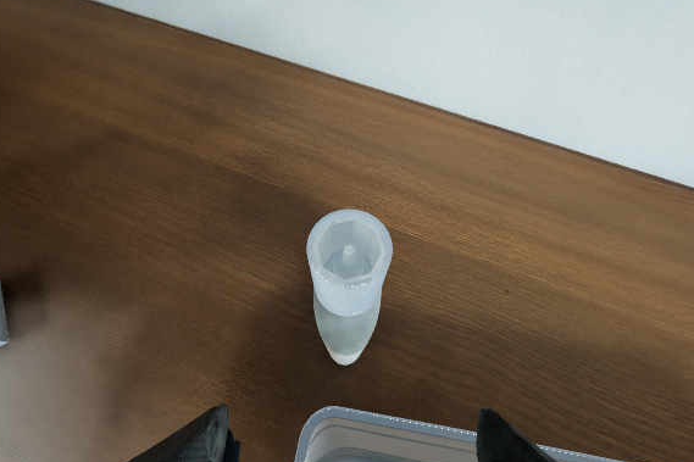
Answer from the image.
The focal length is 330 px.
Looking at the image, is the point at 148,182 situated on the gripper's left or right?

Left, no doubt.

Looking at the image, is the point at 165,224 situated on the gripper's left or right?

Left, no doubt.

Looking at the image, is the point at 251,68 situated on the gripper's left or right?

Left, no doubt.

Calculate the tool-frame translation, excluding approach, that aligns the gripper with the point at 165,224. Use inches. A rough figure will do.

Go 6 inches left and 1 inch up.

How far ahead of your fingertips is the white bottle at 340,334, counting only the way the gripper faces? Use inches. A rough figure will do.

Estimated 2 inches.

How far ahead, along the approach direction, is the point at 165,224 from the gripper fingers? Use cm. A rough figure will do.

19 centimeters.

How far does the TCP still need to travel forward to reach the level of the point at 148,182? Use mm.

209 millimeters in the pointing direction.

